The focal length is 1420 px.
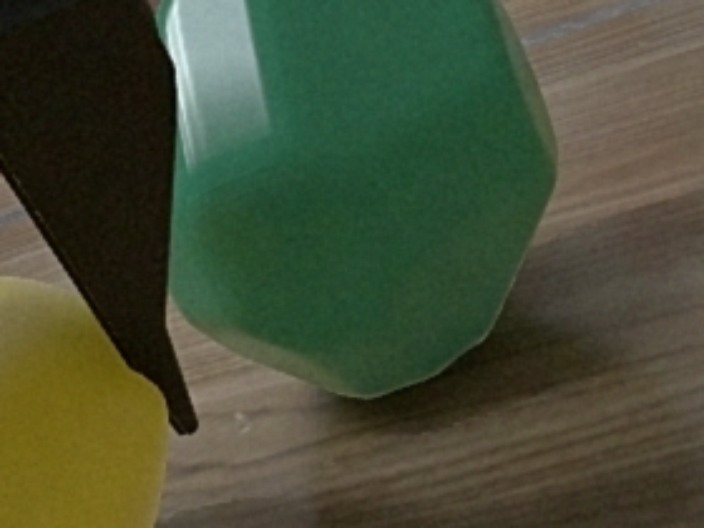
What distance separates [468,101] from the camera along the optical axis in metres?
0.254

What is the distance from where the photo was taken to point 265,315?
0.829ft

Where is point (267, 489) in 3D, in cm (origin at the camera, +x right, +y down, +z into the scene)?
(-1.5, 4.2, 26.6)

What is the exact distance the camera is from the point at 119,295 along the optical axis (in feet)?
0.594

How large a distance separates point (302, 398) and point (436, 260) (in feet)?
0.196

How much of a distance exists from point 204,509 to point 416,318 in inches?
2.14

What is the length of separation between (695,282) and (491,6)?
0.213 ft

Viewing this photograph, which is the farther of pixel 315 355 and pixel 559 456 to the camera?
pixel 315 355

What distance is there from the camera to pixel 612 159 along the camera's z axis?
35.5cm

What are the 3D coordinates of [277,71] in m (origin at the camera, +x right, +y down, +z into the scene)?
(-0.012, -0.033, 0.249)

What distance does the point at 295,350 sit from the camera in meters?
0.257

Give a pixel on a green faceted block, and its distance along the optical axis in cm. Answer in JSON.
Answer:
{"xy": [383, 154], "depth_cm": 24.5}

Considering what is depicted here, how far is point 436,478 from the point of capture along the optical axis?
239mm

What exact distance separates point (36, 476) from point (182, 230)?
0.093 meters

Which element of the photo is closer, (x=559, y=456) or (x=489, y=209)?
(x=559, y=456)

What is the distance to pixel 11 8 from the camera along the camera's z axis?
0.145m

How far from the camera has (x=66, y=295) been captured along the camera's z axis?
215 mm
